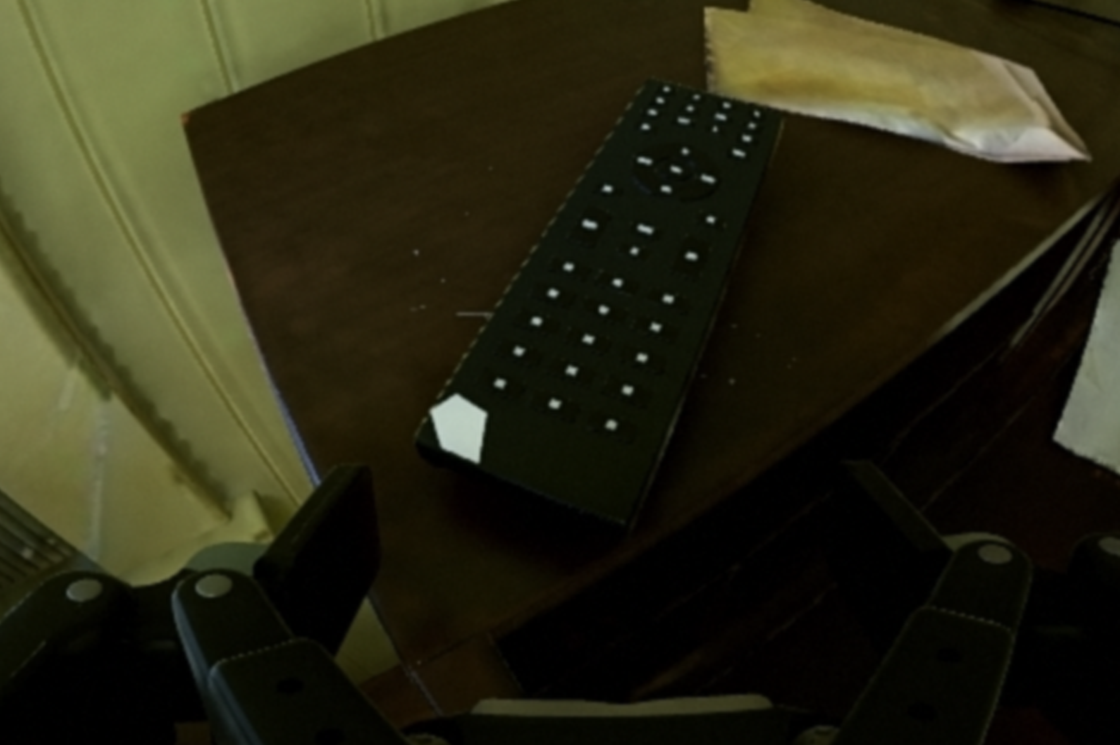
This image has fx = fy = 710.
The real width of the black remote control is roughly 5.1 centimeters.
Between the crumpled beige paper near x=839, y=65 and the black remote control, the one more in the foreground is the black remote control.
